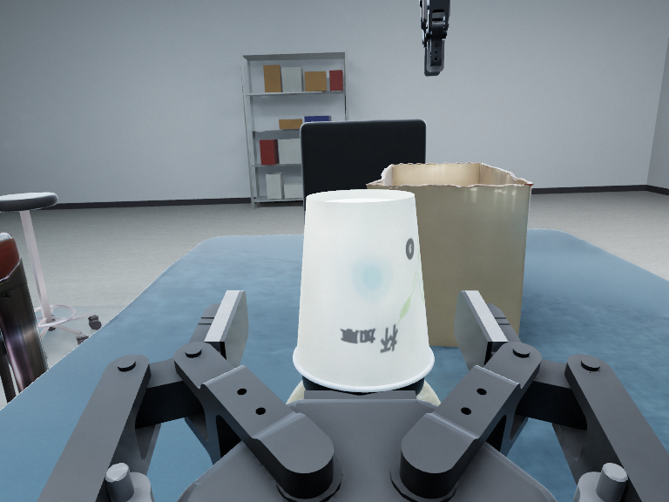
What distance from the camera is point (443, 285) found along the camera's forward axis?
0.429 m

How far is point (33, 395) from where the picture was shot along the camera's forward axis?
1.267 ft

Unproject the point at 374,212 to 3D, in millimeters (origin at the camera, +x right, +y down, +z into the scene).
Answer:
(17, -17, 196)

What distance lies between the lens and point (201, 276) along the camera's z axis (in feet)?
2.248

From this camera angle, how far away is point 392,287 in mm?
202

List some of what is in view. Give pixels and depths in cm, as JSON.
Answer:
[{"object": "white paper cup", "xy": [376, 239], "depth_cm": 19.8}]

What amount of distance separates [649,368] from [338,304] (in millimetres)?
345

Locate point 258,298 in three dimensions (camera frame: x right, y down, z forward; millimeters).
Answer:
(-99, 62, 590)

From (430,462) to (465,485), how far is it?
12 mm

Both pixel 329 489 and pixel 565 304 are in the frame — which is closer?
pixel 329 489

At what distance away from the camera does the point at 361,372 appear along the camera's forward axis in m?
0.204

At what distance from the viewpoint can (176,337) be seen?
485 millimetres

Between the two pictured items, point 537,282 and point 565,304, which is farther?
point 537,282

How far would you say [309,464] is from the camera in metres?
0.093

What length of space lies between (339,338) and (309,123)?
142.9 cm

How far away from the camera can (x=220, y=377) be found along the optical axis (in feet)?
0.399

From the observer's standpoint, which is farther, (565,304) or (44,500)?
(565,304)

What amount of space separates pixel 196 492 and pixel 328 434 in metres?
0.032
